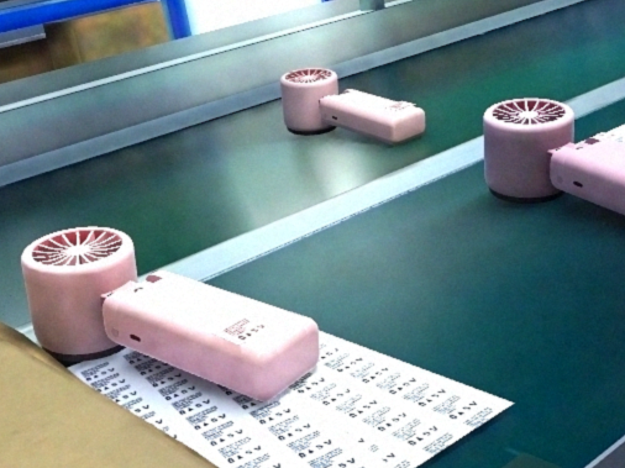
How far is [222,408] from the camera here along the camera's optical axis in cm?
44.0

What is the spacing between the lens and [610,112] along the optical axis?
83.0 centimetres

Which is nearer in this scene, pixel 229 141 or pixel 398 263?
pixel 398 263

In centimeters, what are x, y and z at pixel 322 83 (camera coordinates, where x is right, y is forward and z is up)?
(1.1, 96.3, 15.4)

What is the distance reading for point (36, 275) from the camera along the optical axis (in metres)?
0.498

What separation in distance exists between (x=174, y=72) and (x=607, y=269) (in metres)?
1.248

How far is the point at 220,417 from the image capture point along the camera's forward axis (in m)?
0.431

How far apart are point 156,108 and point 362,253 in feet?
2.639

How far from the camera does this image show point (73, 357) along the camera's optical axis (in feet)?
1.689

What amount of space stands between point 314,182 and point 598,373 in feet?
1.439

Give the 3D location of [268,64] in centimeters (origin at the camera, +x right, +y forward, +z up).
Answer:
(-7.2, 155.6, 27.9)

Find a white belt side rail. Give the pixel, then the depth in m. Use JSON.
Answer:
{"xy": [285, 227], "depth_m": 0.681}

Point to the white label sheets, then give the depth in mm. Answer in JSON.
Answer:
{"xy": [411, 434], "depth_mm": 390}

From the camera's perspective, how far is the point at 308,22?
2026mm

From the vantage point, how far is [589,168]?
0.576 metres

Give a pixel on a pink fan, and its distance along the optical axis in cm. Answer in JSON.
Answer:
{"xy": [621, 174], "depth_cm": 55.8}

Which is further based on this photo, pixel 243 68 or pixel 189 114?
pixel 243 68

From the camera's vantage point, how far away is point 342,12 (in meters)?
2.094

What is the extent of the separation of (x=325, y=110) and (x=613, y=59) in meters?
0.376

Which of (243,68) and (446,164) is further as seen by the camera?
(243,68)
